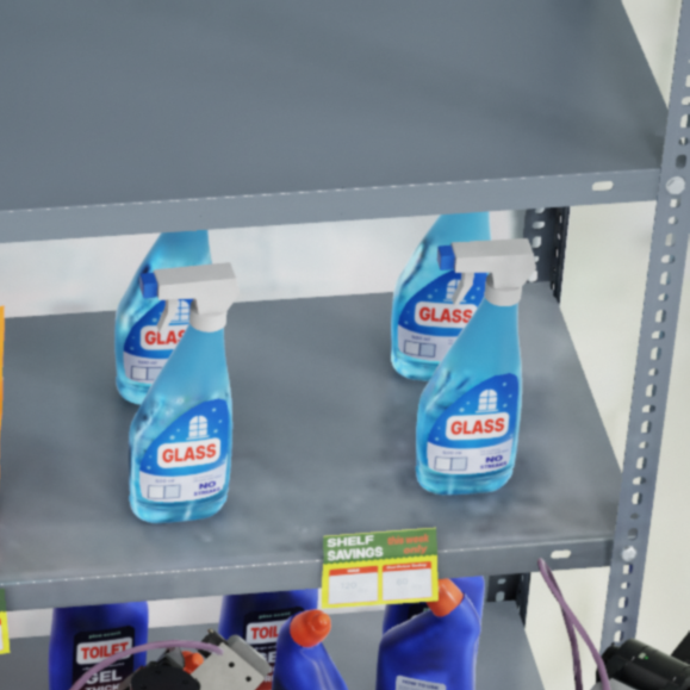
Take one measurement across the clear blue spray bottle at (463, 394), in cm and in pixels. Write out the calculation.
Actual span ≈ 8.5 cm
Edges: (423, 391), (521, 400)
Apparent span = √((521 − 423)² + (400 − 391)²) = 98 px
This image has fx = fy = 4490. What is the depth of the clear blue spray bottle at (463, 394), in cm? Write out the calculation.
Distance from the camera = focal length × actual span / apparent span = 4490 × 8.5 / 98 = 389.4 cm
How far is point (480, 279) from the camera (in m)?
3.97
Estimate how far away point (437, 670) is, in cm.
413.4
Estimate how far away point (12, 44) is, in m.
3.76
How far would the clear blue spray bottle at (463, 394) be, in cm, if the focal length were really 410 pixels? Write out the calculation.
Distance from the camera = focal length × actual span / apparent span = 410 × 8.5 / 98 = 35.6 cm
